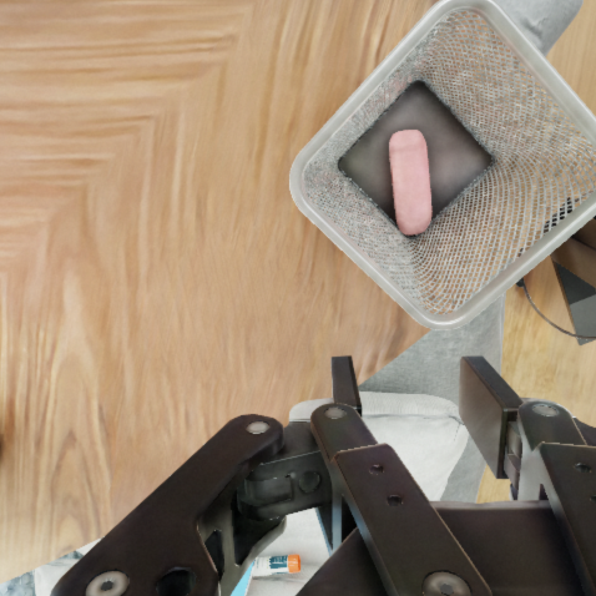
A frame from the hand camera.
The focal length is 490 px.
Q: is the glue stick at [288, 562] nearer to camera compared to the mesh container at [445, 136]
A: No.
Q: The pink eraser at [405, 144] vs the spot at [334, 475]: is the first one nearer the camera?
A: No.
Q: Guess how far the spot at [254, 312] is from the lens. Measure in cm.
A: 33.0 centimeters.
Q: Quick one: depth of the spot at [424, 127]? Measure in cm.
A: 28.3 centimeters.
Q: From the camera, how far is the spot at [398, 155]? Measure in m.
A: 0.277 meters.
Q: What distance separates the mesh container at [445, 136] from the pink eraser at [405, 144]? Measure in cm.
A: 2.6 centimeters.
